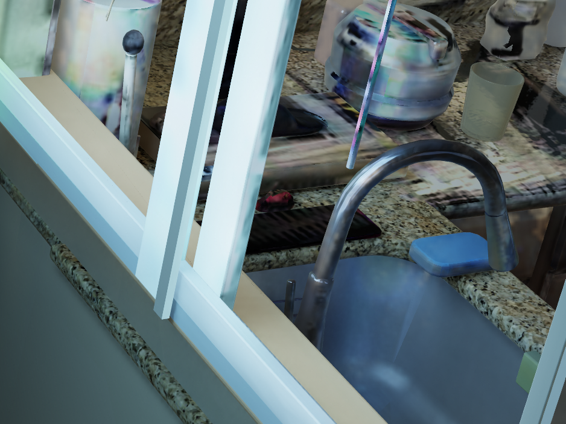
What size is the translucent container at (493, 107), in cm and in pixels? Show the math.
Actual span ≈ 14.1 cm
Opposite edges: (481, 140), (500, 63)
Apparent span = √((500 - 481)² + (140 - 63)²) = 79 px
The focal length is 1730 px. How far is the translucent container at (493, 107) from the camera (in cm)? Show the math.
Depth = focal length · actual span / apparent span = 1730 · 14.1 / 79 = 308.8 cm
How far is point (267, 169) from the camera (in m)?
2.651
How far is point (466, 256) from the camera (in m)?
2.568
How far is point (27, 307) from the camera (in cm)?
257.2
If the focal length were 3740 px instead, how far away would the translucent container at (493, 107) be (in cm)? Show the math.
Depth = focal length · actual span / apparent span = 3740 · 14.1 / 79 = 667.5 cm
